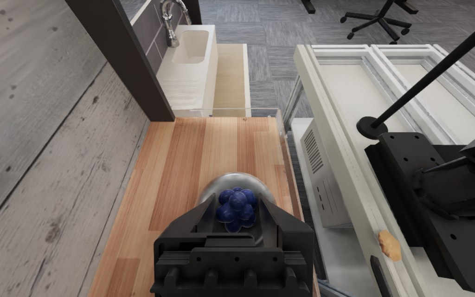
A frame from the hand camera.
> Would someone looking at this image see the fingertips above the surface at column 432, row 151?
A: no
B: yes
A
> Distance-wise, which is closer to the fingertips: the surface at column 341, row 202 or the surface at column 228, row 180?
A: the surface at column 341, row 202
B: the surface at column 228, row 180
B
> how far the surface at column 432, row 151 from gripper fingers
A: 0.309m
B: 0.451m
A
